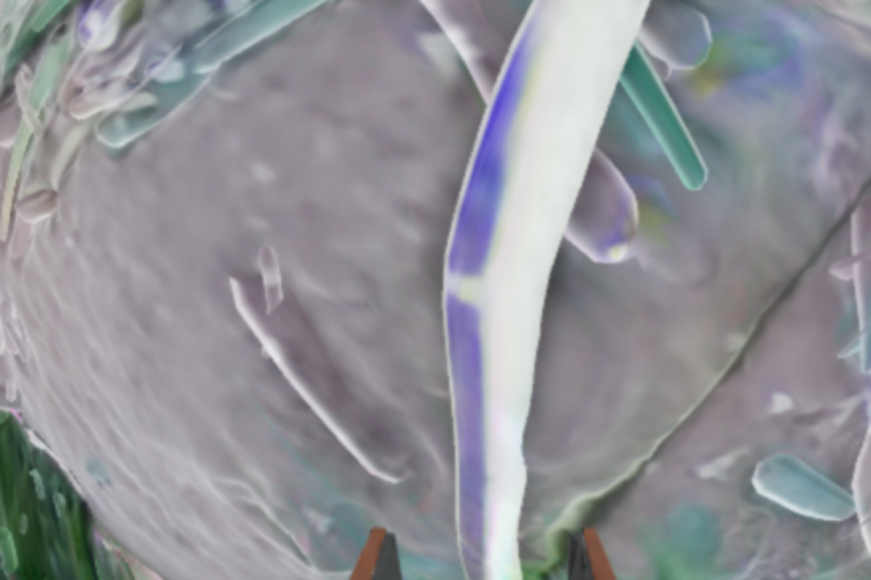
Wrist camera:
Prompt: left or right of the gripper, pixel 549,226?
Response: Right

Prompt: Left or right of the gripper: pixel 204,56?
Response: Left

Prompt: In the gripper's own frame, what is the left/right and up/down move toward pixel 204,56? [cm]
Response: Left 12.7 centimeters, up 18.8 centimeters

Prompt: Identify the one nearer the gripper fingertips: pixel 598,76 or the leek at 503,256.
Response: The leek

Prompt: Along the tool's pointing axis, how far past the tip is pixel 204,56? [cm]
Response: 7.0 centimeters

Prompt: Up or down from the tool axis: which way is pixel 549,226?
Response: Up

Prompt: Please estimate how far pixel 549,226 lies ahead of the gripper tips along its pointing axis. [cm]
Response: 3.4 centimeters

